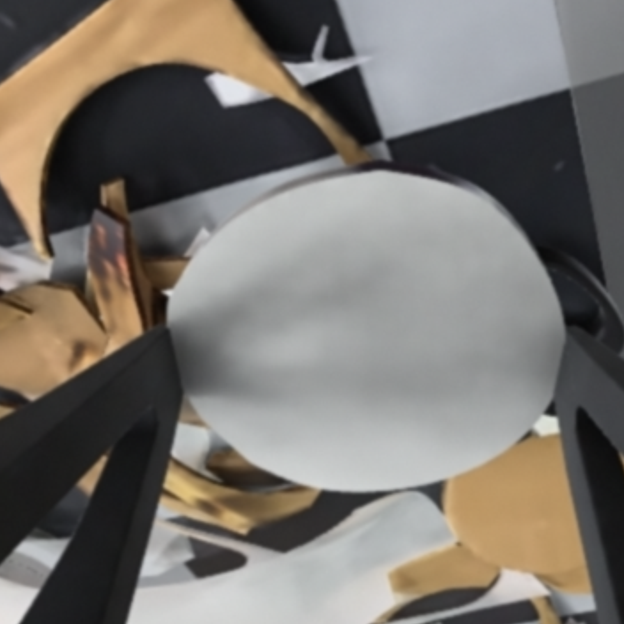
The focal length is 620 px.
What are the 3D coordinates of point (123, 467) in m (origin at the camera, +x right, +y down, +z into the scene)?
(-0.028, 0.023, 0.110)

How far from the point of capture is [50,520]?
27.6 centimetres

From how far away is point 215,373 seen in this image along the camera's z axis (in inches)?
4.78

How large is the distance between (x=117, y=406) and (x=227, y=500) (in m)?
0.143

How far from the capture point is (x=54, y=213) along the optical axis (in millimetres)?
184

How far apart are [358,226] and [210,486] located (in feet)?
0.522

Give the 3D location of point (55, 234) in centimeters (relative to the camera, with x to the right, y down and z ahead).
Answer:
(-6.9, -2.3, 18.8)

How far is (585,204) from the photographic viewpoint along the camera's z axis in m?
0.161

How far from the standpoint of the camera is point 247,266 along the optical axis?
10.5cm

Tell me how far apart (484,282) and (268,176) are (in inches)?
3.28

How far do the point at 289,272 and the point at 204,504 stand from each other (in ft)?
0.502

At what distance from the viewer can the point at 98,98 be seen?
6.30 inches

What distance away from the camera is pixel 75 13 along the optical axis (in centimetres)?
14.7

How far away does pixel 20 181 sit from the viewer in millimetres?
169

